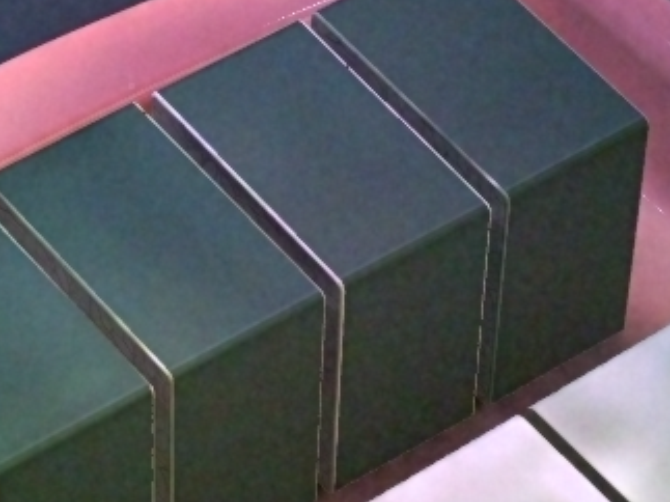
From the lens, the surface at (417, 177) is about 486 millimeters away.
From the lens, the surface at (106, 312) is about 471 millimeters away.
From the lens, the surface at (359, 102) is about 493 millimeters away.
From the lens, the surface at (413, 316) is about 488 millimeters away.
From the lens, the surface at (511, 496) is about 455 millimeters away.
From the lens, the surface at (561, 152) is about 489 millimeters away.
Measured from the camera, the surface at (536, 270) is 498 millimeters away.
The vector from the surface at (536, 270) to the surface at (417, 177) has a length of 21 millimeters.
